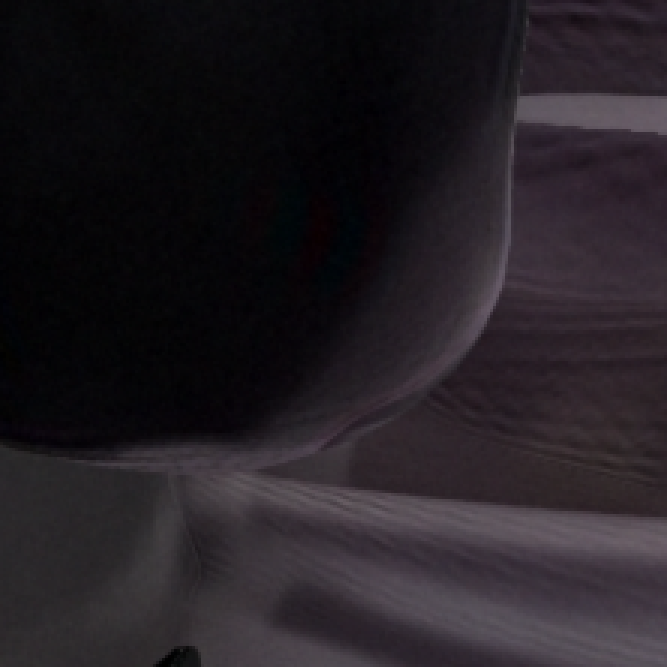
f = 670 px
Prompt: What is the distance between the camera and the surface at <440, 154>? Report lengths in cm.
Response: About 13 centimetres

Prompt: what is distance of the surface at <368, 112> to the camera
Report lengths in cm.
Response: About 12 centimetres

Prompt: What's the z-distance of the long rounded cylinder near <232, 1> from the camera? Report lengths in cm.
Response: About 10 centimetres

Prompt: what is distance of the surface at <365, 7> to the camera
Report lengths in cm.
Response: About 11 centimetres

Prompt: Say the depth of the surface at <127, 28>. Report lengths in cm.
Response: About 10 centimetres

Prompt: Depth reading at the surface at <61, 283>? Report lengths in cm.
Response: About 11 centimetres

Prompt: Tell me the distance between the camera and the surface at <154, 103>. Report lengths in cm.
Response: About 10 centimetres

